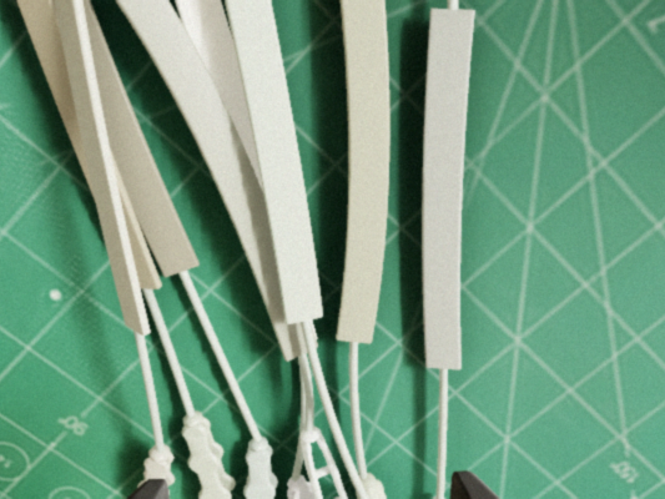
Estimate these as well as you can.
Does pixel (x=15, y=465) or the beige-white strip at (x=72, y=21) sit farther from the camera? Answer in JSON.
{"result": "pixel (x=15, y=465)"}
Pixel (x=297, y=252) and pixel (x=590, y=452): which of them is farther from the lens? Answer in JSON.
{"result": "pixel (x=590, y=452)"}
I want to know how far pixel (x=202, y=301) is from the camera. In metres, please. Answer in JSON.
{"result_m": 0.190}
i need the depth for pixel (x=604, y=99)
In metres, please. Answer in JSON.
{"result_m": 0.170}
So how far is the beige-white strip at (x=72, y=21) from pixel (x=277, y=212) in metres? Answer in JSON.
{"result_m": 0.061}
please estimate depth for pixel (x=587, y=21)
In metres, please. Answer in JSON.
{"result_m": 0.162}
